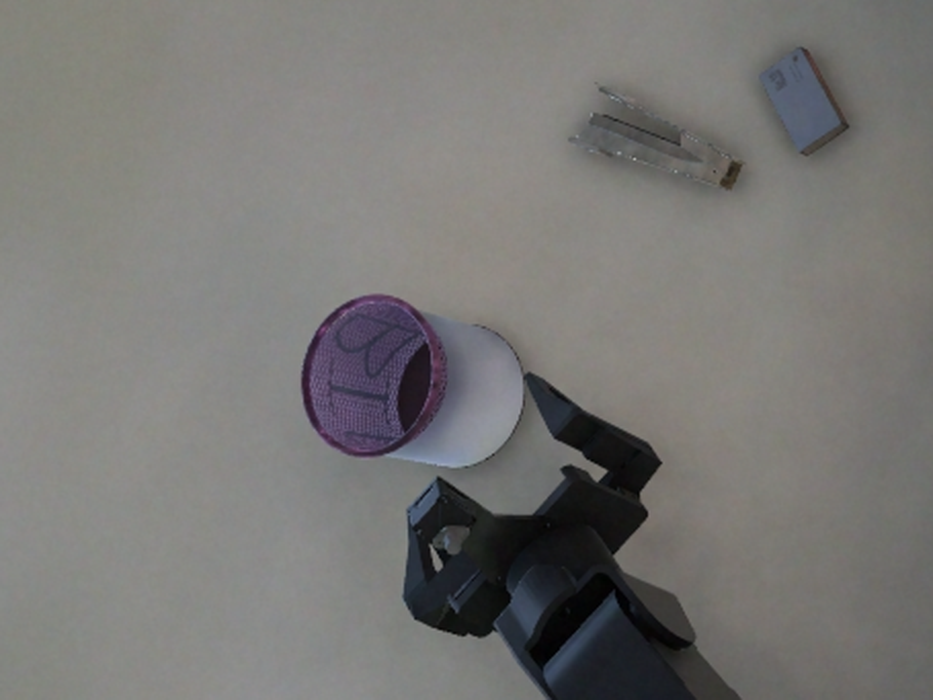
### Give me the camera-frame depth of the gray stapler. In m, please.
Roughly 1.83m

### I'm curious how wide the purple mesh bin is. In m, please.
Roughly 0.09m

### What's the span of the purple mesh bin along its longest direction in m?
Roughly 0.13m

